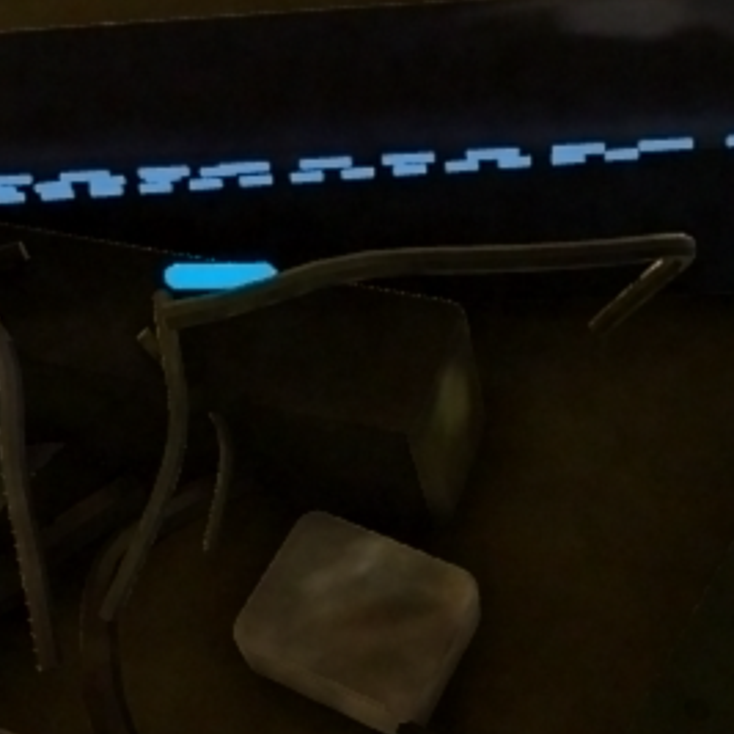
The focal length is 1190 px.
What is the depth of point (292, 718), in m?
0.300
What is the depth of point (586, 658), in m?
0.300
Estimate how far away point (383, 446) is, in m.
0.291
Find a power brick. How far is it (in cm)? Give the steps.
Position in the image: (367, 606)
Opposite edges: (264, 575), (455, 666)
Size in pixels = sqrt((455 - 264)^2 + (666 - 575)^2) = 212 px
Physical size: about 5.3 cm
Depth = focal length * physical size / size in pixels = 1190 * 5.3 / 212 = 29.8 cm
